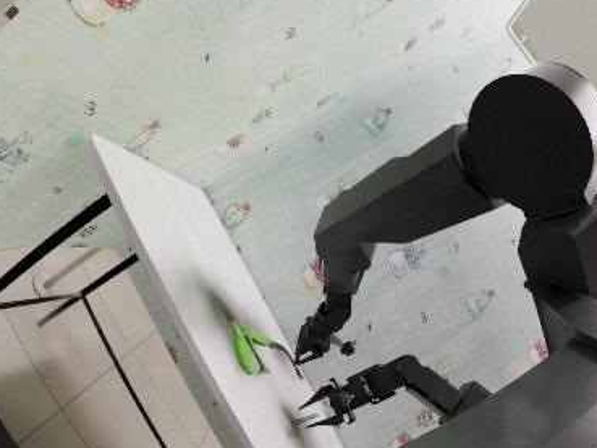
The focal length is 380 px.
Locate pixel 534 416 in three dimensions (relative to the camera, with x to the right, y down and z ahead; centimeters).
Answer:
(15.4, 11.0, 18.4)

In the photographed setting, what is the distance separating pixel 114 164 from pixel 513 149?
54.4 cm

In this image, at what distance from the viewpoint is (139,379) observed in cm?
144.8

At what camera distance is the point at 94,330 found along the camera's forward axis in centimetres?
133.9

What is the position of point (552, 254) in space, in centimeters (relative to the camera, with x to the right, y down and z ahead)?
(22.7, 1.8, 28.5)

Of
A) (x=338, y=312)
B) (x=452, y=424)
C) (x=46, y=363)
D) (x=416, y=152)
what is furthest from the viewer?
(x=46, y=363)

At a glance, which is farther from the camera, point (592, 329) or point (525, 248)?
point (525, 248)

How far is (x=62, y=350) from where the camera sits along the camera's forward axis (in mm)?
1091

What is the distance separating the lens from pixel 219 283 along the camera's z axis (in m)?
0.74

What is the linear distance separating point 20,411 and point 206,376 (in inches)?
30.94

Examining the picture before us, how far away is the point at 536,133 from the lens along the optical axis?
267mm

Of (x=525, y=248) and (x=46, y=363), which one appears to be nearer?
(x=525, y=248)

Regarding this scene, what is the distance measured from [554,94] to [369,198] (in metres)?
0.28

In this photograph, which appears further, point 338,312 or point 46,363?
point 46,363

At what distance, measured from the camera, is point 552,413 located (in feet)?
0.58

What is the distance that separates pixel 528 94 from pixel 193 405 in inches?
77.24

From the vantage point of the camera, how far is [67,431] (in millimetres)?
891

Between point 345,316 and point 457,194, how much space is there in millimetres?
522

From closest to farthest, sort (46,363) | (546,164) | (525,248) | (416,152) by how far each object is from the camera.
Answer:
1. (546,164)
2. (525,248)
3. (416,152)
4. (46,363)

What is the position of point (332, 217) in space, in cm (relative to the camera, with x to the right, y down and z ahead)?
(5.3, -1.0, 58.4)

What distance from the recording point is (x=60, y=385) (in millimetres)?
985

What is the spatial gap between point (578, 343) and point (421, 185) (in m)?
0.23

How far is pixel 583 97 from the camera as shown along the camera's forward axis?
0.24 m
